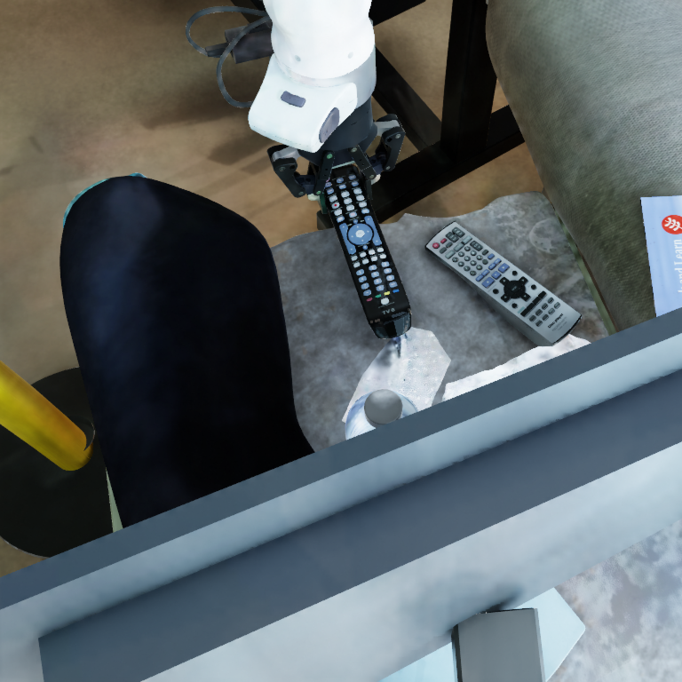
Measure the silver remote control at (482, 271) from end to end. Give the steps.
Real span ≈ 19.3 cm
Opposite edges: (434, 235), (567, 335)
Span in pixels = √((567 - 434)² + (335 - 235)²) = 166 px
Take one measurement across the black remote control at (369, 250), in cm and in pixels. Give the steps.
Real span ≈ 4.7 cm
Opposite edges: (345, 259), (387, 244)
Span in pixels = √((387 - 345)² + (259 - 244)²) = 45 px
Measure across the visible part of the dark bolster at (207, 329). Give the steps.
Real span ≈ 17.7 cm
Opposite edges: (78, 363), (283, 309)
Span in pixels = √((283 - 78)² + (363 - 309)²) = 212 px
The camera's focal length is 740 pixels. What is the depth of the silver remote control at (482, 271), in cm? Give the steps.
Depth = focal length · real span / span in pixels = 740 · 19.3 / 166 = 86.0 cm
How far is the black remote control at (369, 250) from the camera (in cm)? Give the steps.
Depth = focal length · real span / span in pixels = 740 · 4.7 / 45 = 77.3 cm
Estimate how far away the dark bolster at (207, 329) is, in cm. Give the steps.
Depth = focal length · real span / span in pixels = 740 · 17.7 / 212 = 61.8 cm
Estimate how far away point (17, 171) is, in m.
1.527
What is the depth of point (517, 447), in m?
0.341
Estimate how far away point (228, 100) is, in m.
0.668
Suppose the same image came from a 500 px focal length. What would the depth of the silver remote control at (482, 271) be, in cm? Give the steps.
Depth = focal length · real span / span in pixels = 500 · 19.3 / 166 = 58.1 cm
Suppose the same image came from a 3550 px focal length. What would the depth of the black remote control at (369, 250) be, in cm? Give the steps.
Depth = focal length · real span / span in pixels = 3550 · 4.7 / 45 = 370.8 cm
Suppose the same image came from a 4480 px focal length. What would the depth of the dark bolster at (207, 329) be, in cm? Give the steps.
Depth = focal length · real span / span in pixels = 4480 · 17.7 / 212 = 374.0 cm
